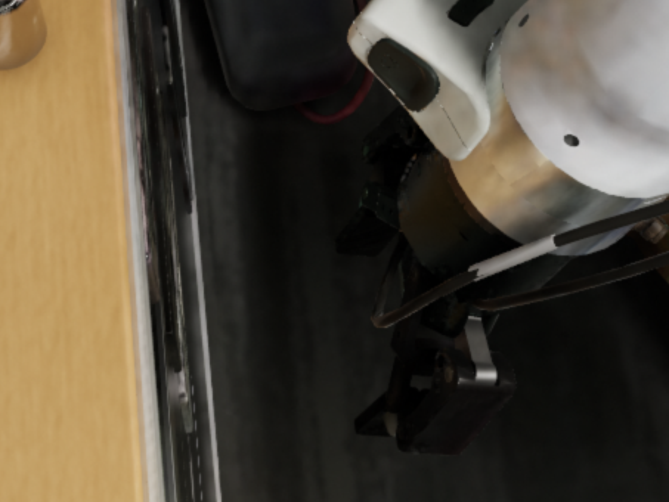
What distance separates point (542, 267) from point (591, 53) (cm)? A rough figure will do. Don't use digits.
thirteen centimetres
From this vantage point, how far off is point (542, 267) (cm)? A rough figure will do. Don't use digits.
seventy-four centimetres
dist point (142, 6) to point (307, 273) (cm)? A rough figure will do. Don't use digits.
seventy-seven centimetres
